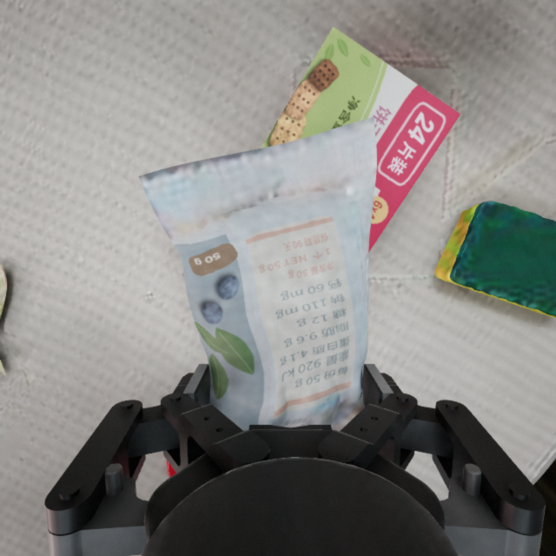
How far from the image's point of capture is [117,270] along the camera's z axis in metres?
0.293

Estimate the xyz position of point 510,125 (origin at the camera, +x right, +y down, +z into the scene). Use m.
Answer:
(0.177, -0.116, 0.276)

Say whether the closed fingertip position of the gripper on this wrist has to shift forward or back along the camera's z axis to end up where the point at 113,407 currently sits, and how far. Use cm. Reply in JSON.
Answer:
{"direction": "back", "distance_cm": 5.7}

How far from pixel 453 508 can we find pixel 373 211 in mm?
170

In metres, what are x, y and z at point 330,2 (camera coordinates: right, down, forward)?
(0.038, -0.202, 0.264)

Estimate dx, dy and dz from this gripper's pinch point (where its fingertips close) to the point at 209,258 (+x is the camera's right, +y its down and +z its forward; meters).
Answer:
(-0.039, -0.066, -0.022)

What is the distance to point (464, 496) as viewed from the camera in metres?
0.109

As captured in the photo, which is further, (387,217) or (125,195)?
(125,195)

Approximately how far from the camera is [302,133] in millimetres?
227

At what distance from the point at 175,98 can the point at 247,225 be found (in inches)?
6.20

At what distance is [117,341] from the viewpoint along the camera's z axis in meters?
0.301

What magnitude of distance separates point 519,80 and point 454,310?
181mm

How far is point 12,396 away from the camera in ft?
1.012

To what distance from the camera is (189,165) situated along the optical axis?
181 mm

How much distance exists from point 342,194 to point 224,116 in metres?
0.143

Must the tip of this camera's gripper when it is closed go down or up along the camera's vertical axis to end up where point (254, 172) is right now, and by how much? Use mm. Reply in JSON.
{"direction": "up", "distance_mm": 109}

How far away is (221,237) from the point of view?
0.599 ft

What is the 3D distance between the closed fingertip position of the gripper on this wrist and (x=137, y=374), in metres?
0.162

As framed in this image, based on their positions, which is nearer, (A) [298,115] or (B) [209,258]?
(B) [209,258]

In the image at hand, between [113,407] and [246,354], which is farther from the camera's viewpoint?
[246,354]

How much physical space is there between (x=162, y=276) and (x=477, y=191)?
0.259 metres

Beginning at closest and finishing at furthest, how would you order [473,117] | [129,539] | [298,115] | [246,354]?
[129,539]
[246,354]
[298,115]
[473,117]

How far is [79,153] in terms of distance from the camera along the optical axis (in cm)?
28.0

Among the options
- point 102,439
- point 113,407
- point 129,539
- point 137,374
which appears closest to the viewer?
point 129,539

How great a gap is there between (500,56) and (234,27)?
19.9 centimetres

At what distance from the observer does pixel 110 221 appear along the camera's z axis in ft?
0.943

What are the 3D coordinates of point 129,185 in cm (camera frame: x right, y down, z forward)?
(-11.6, -7.3, 28.3)
